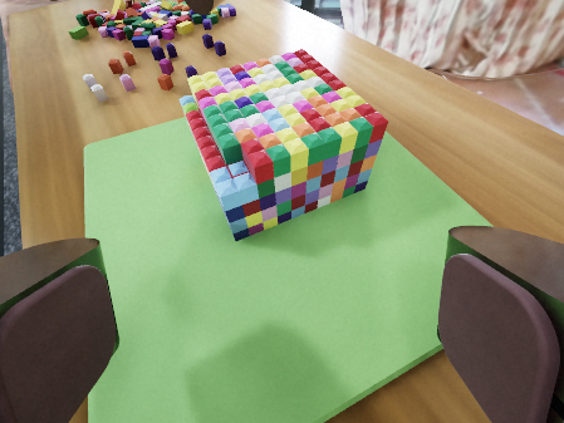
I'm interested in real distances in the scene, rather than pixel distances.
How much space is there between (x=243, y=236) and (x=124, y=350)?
68 mm

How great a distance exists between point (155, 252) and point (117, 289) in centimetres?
2.2

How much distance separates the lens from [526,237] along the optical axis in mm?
68

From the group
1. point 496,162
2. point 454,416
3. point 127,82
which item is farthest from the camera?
point 127,82

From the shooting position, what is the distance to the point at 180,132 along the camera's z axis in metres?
0.190

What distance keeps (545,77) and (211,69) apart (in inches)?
59.66

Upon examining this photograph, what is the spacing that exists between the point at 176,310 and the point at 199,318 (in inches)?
0.44

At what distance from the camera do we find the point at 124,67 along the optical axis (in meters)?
0.260

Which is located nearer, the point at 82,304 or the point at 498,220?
the point at 82,304

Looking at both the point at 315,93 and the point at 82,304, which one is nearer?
the point at 82,304

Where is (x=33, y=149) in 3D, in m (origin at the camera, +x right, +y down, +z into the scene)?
(-0.181, -0.045, 0.190)

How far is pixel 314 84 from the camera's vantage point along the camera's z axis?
5.28 inches

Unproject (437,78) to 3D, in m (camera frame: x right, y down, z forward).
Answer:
(0.137, -0.117, 0.230)

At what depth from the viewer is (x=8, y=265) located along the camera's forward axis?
0.062 meters

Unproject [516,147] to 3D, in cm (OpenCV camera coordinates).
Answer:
(15.7, -4.3, 17.6)

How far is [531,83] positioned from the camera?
1079mm

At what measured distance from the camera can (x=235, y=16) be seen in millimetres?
328

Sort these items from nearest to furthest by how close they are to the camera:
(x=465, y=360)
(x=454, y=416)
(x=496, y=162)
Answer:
(x=465, y=360) < (x=454, y=416) < (x=496, y=162)

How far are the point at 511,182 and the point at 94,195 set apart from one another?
0.823ft

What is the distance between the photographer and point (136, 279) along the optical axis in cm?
12.6

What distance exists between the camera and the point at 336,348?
10.6cm

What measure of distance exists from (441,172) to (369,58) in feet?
0.506

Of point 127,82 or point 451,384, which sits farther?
point 127,82
